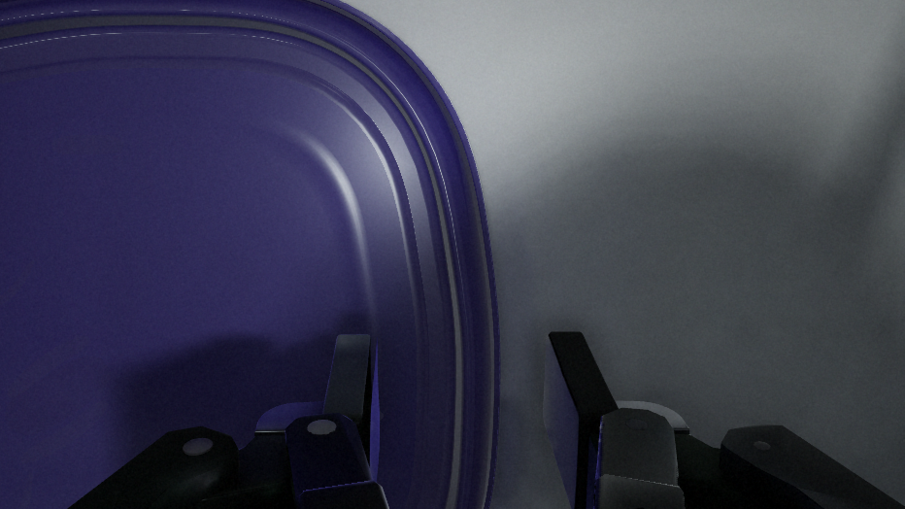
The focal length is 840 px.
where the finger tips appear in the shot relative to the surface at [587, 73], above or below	Below
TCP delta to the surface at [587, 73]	Right by 3 cm, up by 6 cm, forward by 3 cm
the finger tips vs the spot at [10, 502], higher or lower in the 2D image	Higher
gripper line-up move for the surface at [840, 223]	Right by 9 cm, up by 3 cm
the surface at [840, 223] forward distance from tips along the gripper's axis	2 cm
